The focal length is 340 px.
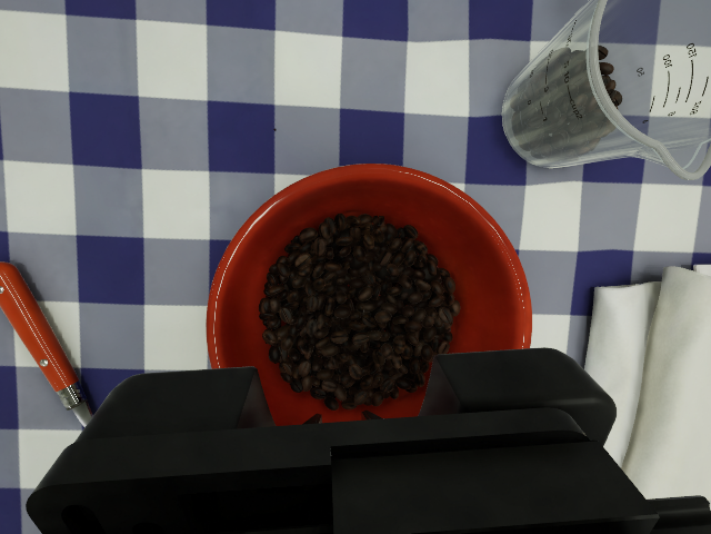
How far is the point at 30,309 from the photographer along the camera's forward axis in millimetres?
200

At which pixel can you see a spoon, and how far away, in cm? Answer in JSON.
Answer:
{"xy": [46, 353], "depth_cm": 20.2}

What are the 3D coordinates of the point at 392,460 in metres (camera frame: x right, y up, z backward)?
(0.004, -0.020, -0.036)

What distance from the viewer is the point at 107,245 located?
8.26 inches

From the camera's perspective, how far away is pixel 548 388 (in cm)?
4.4

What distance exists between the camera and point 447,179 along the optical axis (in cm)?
22.4

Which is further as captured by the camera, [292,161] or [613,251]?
[613,251]

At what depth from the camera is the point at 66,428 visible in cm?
21.9

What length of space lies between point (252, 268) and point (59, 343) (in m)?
0.14

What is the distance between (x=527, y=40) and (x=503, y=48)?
0.050ft

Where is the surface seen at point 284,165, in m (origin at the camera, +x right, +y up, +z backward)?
(-0.045, 0.064, -0.214)

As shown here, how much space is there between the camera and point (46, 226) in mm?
206

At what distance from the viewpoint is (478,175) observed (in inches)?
8.86

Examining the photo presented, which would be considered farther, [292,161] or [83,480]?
[292,161]

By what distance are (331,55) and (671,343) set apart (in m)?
0.26

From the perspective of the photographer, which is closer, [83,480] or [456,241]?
[83,480]

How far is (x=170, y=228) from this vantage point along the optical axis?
0.21m

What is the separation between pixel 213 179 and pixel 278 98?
0.06 metres
